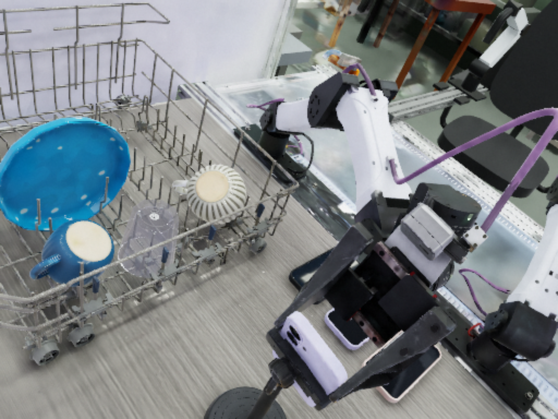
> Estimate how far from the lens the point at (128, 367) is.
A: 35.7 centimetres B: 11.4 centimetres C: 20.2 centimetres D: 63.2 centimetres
D
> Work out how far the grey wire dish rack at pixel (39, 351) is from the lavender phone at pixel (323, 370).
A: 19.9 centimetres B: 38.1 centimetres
B
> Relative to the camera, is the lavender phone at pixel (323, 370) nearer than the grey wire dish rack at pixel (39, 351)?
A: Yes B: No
A
